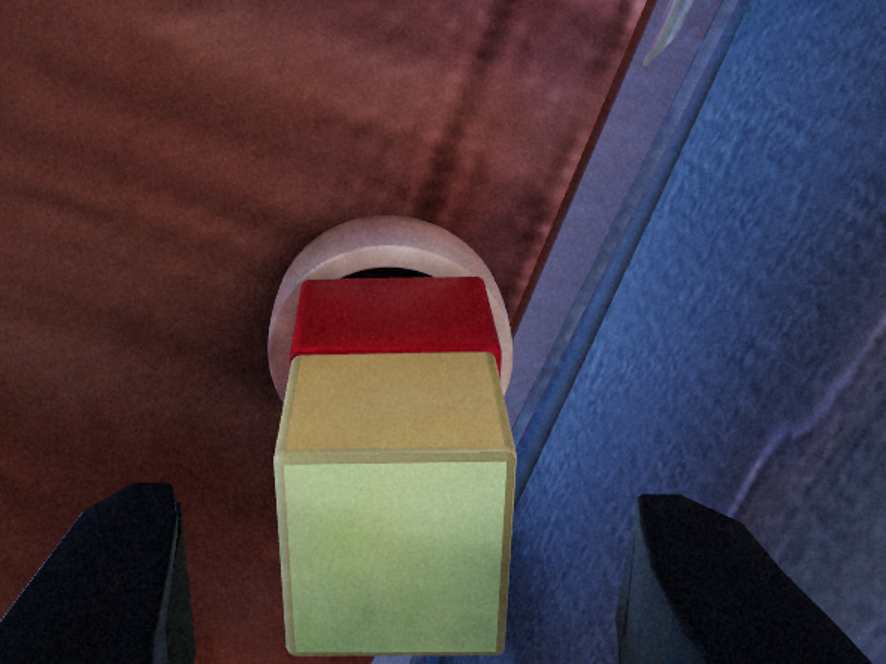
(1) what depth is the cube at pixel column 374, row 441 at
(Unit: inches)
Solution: Approx. 5in
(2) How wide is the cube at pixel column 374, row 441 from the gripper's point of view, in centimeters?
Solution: Approx. 3cm
